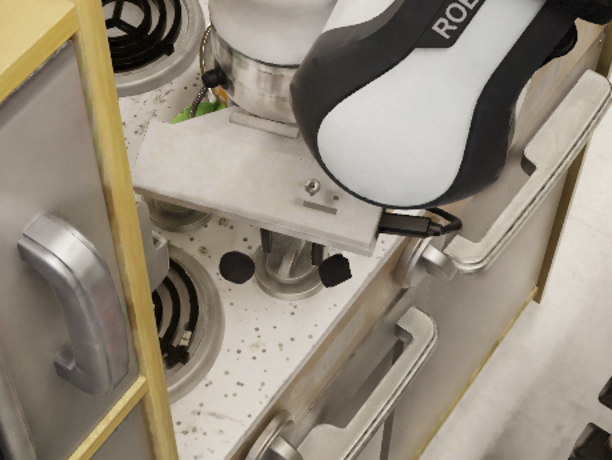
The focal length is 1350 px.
How far is pixel (447, 424) from me, looking through this camera? (Unit: centimeters)
The depth of pixel (447, 424) is 147.3 cm.
Could you estimate how far the oven knob at (428, 252) is from the camera? (Unit: centimeters)
The image puts the oven knob at (428, 252) at a depth of 96.0 cm.
Distance of pixel (330, 415) from the lens? (Unit: centimeters)
The camera sees pixel (330, 415) at a depth of 101.4 cm.
What's the camera's distance to pixel (236, 359)? (Unit: centimeters)
The depth of pixel (236, 359) is 87.1 cm.
Work out how far pixel (392, 103) is from the camera's viewpoint. (Unit: centimeters)
From where the picture was taken, pixel (392, 103) is about 55.0 cm away.
Camera-wise, pixel (431, 434) or pixel (178, 351), which is closer?
Comparing how far pixel (431, 434) and pixel (178, 351) are from the camera, the nearer is pixel (178, 351).
